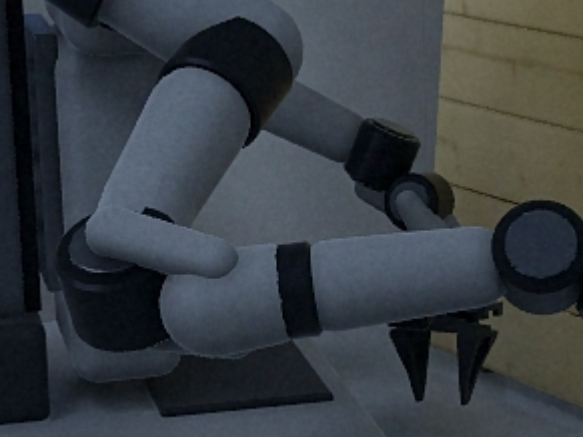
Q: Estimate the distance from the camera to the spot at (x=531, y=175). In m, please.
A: About 2.35 m from the camera.
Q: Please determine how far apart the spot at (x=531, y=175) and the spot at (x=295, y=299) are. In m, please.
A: Close to 1.01 m.
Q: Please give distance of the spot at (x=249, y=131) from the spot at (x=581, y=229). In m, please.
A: I'd say 0.31 m.
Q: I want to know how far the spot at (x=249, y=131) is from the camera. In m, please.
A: It's roughly 1.58 m from the lens.
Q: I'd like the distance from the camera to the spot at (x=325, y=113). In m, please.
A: 2.11 m from the camera.
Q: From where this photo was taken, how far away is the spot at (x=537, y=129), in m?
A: Approximately 2.33 m.
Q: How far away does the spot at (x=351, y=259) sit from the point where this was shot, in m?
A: It's roughly 1.37 m from the lens.
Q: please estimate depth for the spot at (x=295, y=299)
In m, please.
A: That's 1.37 m.
